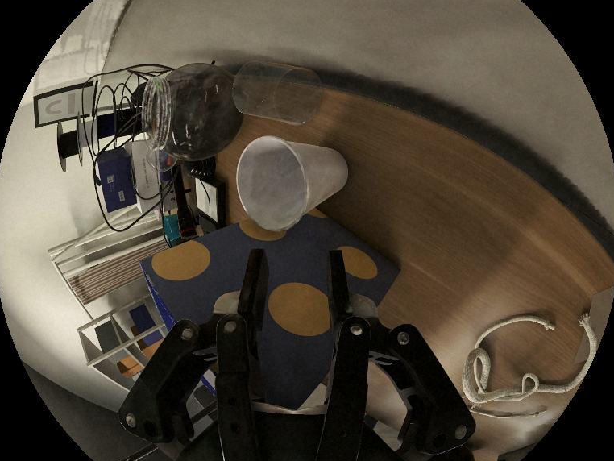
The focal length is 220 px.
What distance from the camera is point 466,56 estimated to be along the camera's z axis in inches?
2.54

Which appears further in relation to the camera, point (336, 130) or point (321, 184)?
point (336, 130)

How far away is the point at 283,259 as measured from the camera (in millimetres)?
200

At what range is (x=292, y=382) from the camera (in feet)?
0.34

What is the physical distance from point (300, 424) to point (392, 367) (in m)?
0.05

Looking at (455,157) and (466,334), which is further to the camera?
(466,334)

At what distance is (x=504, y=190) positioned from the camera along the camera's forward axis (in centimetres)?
15.1

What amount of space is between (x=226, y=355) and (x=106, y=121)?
993 mm

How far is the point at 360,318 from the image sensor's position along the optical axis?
77 millimetres

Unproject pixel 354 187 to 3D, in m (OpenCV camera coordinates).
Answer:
(0.058, -0.053, 0.259)

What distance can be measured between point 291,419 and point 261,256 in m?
0.07

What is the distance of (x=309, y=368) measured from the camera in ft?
0.38

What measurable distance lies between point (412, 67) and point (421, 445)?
0.23 m

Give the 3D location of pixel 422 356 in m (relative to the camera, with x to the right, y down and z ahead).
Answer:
(0.043, 0.047, 0.063)

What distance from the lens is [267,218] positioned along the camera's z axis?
0.22 metres

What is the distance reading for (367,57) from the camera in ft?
0.48

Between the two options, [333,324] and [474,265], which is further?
[474,265]
